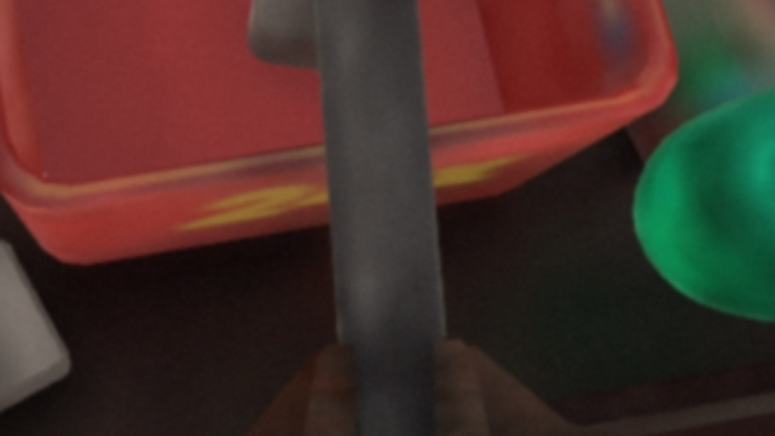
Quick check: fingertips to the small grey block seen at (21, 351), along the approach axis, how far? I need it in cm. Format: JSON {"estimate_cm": 6.5}
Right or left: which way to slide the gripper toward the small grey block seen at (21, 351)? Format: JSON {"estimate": "left"}
